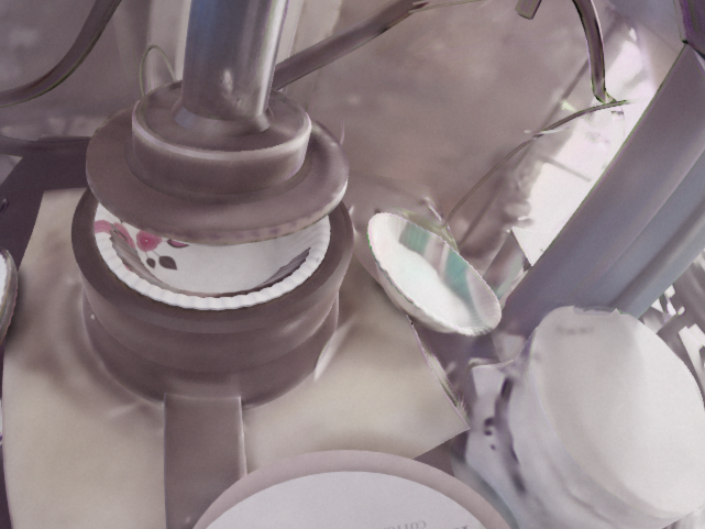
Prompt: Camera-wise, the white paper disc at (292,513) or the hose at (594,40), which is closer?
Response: white paper disc

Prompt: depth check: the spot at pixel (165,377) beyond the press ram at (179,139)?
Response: yes

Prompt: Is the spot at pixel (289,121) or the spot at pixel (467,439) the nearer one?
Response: spot at pixel (289,121)

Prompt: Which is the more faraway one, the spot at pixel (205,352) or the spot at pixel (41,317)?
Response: spot at pixel (41,317)

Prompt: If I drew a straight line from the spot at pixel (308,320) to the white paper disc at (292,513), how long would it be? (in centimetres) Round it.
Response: 12

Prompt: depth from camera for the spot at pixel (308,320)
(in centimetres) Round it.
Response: 25

